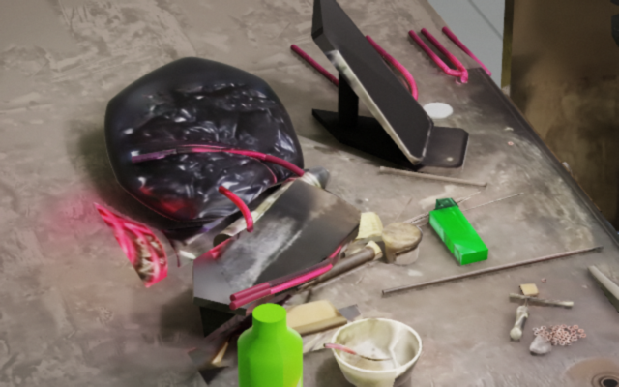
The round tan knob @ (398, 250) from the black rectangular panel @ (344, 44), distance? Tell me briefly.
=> About 20 centimeters.
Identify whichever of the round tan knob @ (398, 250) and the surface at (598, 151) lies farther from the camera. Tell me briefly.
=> Farther: the surface at (598, 151)
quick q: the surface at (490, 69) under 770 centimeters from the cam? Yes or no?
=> yes
